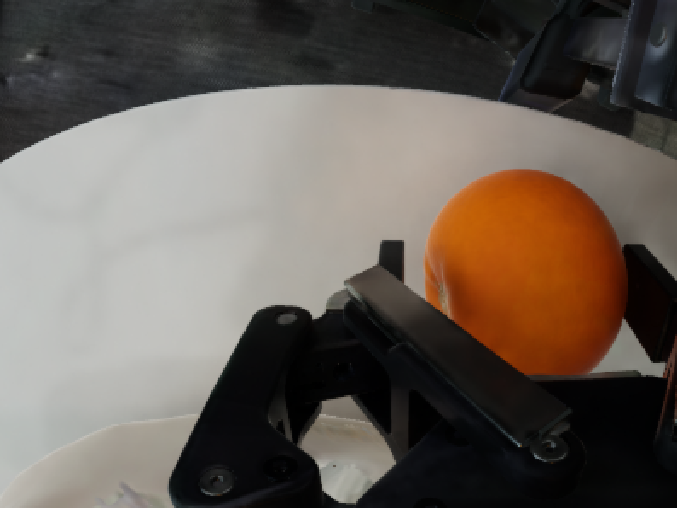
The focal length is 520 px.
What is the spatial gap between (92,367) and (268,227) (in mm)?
126

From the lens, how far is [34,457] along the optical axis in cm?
27.9

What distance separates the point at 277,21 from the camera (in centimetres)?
90.3

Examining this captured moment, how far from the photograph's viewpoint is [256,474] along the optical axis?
0.243 ft

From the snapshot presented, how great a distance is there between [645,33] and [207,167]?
16.3 centimetres

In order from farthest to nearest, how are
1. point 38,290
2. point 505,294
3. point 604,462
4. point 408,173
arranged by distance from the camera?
point 38,290 → point 408,173 → point 505,294 → point 604,462

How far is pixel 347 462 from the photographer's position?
169 millimetres

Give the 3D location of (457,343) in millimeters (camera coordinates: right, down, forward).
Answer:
(21, 16, 90)

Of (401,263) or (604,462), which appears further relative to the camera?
(401,263)

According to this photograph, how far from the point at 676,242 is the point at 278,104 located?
0.573 feet

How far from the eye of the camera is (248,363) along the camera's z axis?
0.329ft

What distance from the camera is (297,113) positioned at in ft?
0.625

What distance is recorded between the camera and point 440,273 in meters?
0.157

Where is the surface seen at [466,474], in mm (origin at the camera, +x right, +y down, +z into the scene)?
(19, 34, 74)

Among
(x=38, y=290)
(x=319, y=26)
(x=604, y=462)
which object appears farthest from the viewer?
(x=319, y=26)

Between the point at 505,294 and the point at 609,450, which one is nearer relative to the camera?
the point at 609,450

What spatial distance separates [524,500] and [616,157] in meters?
0.159

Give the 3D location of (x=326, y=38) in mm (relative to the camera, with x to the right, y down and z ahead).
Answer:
(-30, -396, 904)

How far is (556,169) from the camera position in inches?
7.32

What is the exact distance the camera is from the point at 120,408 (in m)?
0.252

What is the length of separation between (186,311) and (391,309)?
0.145 m

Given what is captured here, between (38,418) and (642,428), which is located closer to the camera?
(642,428)

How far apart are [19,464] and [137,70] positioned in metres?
0.866
